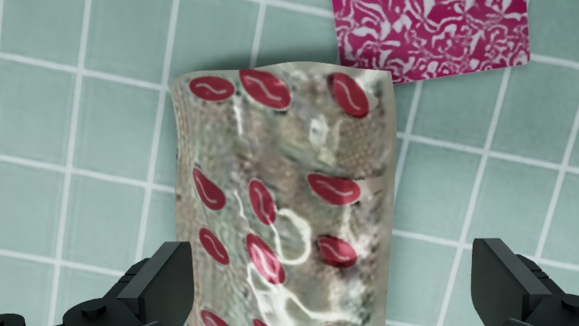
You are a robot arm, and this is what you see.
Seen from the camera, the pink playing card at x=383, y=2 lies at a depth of 20.9 cm.
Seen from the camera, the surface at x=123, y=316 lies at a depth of 10.3 cm.
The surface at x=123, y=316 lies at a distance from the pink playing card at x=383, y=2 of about 16.6 cm.
